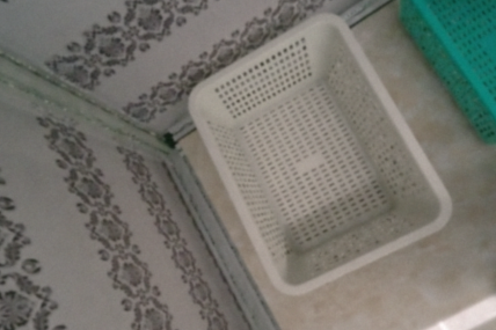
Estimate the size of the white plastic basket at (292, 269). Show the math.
Real size ≈ 35.0 cm
Edges: (263, 45), (371, 261)
Size in pixels = √((371 − 263)² + (261 − 45)²) = 241 px
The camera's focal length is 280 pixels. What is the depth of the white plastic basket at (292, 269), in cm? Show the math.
Distance = focal length × real size / size in pixels = 280 × 35.0 / 241 = 40.7 cm
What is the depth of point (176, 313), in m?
0.362
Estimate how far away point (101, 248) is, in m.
0.305
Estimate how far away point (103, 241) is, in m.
0.314
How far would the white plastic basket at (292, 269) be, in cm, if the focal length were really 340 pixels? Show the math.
Distance = focal length × real size / size in pixels = 340 × 35.0 / 241 = 49.4 cm
